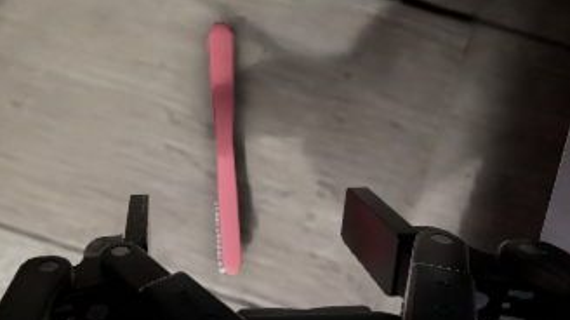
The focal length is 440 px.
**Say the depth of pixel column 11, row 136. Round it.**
around 21 centimeters

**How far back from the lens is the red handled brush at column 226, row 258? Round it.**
around 21 centimeters

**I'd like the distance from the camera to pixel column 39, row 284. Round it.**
around 9 centimeters

